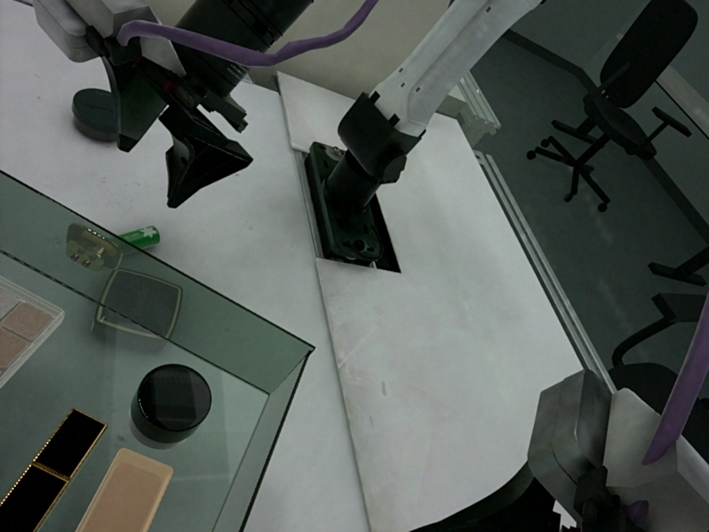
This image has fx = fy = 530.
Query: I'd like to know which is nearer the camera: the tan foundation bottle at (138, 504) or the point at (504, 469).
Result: the tan foundation bottle at (138, 504)
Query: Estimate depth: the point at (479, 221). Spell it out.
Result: thirty-six inches
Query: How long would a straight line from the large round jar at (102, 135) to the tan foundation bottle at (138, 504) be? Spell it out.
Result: seventeen inches
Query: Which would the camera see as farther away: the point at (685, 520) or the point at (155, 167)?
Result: the point at (155, 167)
